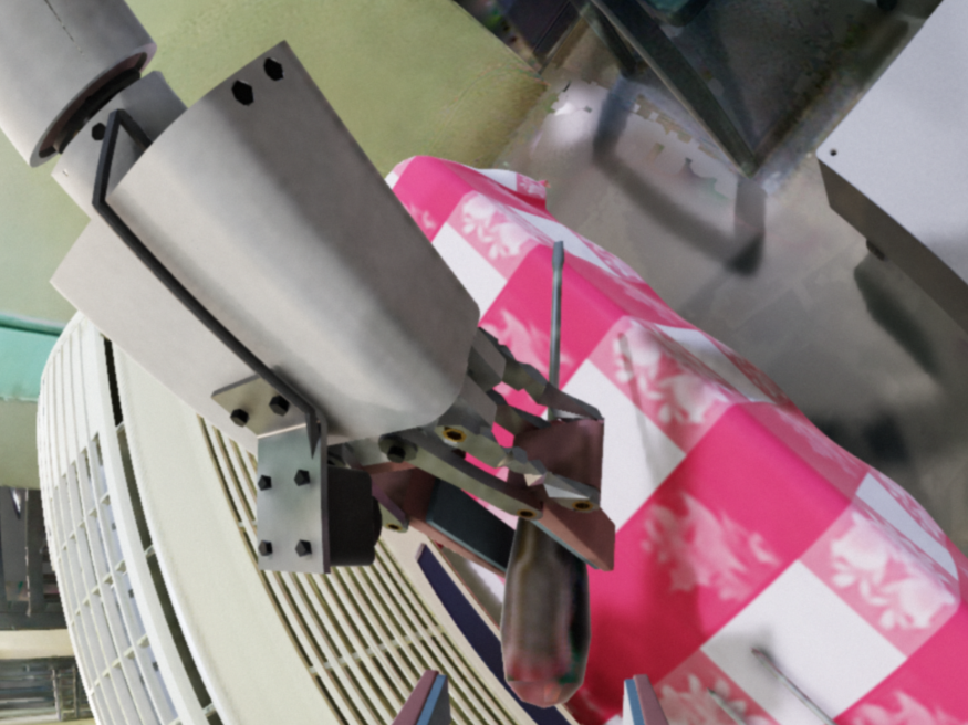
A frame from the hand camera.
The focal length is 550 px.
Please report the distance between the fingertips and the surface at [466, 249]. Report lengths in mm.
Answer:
373 mm
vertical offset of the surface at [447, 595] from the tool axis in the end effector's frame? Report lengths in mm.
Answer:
Down: 41 mm
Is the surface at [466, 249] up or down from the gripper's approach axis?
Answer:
Up
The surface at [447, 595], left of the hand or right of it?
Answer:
Left
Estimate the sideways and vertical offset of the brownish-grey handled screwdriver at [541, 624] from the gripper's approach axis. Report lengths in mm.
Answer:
Right: 1 mm / up: 15 mm
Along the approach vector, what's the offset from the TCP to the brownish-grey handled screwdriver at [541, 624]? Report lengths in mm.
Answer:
25 mm
